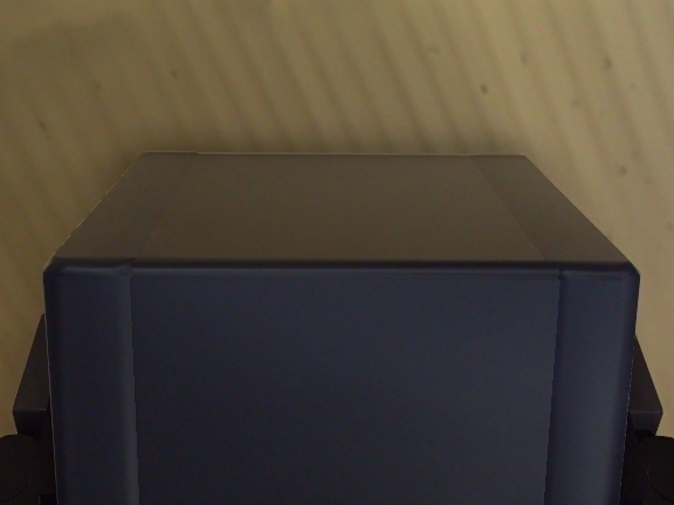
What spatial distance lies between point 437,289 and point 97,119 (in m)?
0.077

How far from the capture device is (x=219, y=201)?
129 mm

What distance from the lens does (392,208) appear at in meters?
0.126

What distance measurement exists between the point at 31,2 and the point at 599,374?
100mm

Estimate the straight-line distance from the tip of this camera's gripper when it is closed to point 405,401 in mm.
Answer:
39

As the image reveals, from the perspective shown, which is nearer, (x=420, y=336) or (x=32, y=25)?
(x=420, y=336)

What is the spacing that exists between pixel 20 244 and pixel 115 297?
0.069m

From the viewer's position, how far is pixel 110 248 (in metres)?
0.108

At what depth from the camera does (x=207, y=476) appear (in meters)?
0.109

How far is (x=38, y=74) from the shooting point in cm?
15.9

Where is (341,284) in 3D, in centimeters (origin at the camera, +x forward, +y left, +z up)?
(10.3, 0.0, -0.3)

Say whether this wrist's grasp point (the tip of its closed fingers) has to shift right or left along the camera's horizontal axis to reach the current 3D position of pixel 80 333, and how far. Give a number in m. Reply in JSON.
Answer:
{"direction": "left", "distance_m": 0.025}

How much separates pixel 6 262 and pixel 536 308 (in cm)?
9.5

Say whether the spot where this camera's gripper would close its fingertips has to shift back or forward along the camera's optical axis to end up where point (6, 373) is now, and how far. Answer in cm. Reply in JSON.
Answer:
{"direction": "forward", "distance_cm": 2.7}

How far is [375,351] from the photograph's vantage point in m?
0.105

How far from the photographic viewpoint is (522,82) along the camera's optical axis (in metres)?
0.160

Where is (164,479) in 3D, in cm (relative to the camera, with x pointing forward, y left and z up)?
(10.9, 1.8, -2.3)

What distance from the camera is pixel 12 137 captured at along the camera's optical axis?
16.1 cm

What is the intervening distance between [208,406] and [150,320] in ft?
0.035

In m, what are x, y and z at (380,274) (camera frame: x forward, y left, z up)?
(0.104, -0.004, -0.002)

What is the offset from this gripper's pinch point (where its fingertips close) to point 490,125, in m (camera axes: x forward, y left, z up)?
(0.017, -0.024, 0.032)

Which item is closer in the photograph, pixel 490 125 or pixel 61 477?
pixel 61 477

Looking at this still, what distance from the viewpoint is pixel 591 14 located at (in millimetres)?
157

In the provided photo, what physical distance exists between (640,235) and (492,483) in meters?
0.070

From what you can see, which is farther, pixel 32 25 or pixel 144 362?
pixel 32 25
